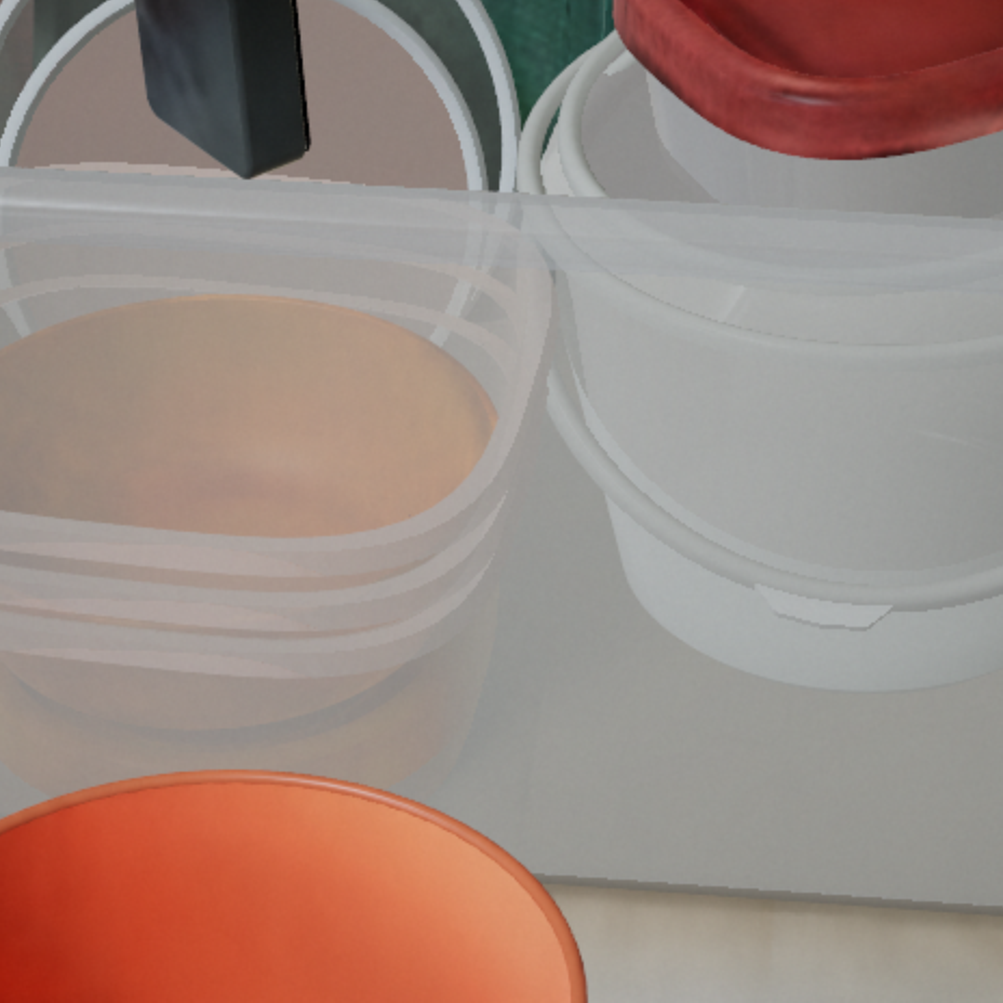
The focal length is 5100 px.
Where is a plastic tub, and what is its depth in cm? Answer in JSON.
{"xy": [221, 565], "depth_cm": 63.0}
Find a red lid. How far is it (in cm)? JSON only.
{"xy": [803, 48], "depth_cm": 67.2}
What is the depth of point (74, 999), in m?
0.535
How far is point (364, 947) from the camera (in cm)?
53.4
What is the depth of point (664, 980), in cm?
64.8
